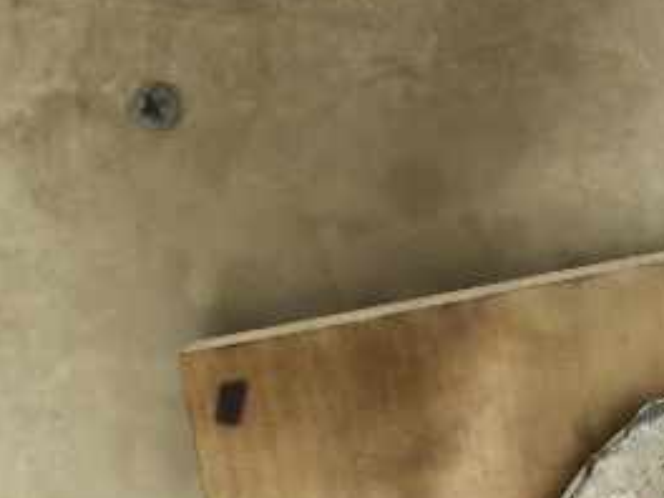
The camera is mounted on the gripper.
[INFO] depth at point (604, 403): 162 millimeters.
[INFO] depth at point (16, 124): 188 millimeters.
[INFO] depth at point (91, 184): 187 millimeters.
